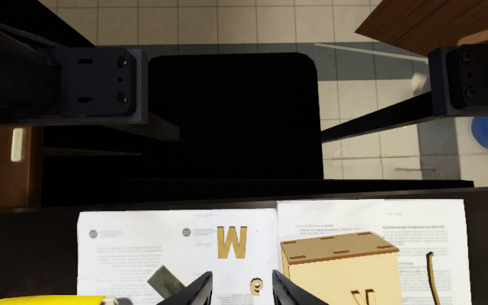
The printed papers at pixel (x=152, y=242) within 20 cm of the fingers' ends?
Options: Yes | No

Yes

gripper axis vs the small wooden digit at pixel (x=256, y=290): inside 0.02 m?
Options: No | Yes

No

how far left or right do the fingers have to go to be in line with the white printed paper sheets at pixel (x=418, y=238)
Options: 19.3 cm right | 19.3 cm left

19.3 cm right

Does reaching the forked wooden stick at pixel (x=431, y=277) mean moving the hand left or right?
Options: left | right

right

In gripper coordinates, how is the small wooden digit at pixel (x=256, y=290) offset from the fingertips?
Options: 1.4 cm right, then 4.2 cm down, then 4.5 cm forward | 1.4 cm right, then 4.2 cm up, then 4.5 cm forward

1.4 cm right, then 4.2 cm down, then 4.5 cm forward

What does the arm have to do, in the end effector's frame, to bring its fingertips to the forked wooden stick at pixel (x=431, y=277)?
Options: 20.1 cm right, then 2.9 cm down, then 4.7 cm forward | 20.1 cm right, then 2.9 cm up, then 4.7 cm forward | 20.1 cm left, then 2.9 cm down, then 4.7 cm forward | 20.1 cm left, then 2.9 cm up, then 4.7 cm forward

20.1 cm right, then 2.9 cm down, then 4.7 cm forward

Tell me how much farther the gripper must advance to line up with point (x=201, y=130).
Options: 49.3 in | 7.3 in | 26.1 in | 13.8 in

13.8 in

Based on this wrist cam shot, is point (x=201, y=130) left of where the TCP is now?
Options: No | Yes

Yes

